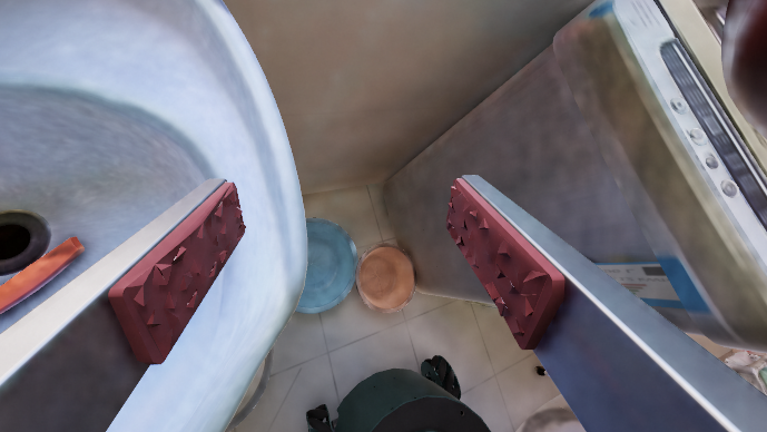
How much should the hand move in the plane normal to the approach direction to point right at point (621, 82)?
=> 34.8 cm to the right; 2.0 cm up
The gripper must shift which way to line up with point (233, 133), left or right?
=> left
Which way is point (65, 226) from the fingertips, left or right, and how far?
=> 29.0 cm to the left
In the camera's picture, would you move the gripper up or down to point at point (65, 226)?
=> down
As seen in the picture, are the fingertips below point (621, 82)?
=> yes
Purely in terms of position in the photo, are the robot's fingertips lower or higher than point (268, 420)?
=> higher
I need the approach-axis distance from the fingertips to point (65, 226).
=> 16.9 cm
